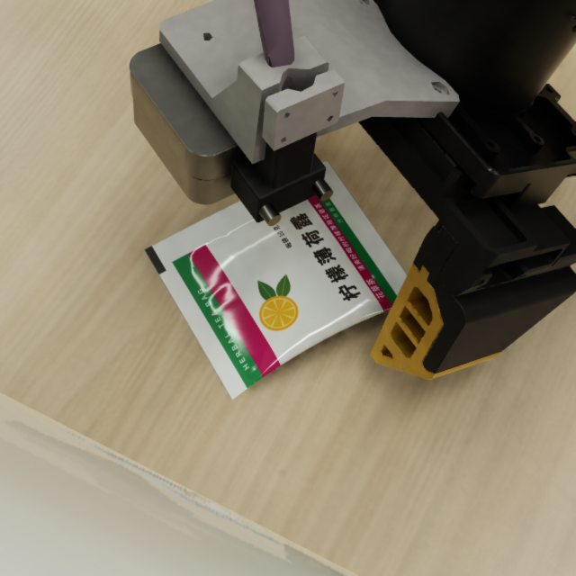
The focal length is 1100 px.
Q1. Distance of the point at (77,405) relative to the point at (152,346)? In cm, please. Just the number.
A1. 3.4

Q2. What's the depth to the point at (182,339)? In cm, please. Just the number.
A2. 40.3

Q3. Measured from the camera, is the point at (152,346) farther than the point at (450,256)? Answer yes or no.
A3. Yes

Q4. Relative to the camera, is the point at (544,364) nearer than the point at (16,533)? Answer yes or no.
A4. No

